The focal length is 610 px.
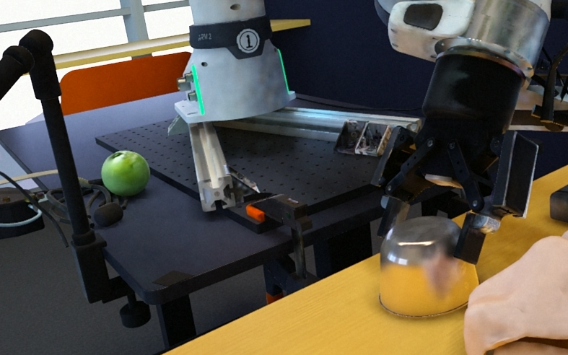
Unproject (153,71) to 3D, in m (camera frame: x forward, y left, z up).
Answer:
(2.253, 0.475, 0.388)

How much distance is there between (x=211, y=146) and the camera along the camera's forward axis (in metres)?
0.86

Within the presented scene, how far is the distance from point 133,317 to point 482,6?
1.709ft

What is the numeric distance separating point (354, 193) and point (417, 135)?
21.1 centimetres

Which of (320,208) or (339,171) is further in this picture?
(339,171)

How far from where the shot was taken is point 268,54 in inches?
36.43

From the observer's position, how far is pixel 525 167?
0.45m

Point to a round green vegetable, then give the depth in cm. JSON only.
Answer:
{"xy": [123, 172], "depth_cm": 82.1}

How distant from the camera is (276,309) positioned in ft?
1.71

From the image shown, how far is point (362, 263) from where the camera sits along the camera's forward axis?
57.8 cm

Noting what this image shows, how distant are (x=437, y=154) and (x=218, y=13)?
0.47 m

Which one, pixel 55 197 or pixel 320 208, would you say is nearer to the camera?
pixel 320 208

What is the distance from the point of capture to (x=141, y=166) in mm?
837

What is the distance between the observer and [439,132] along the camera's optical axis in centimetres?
52.0

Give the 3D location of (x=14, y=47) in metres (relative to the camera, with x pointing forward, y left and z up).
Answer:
(0.597, 0.257, 0.124)

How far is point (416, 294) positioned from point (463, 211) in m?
0.33

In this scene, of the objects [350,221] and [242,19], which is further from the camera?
[242,19]

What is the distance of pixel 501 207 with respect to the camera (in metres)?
0.45
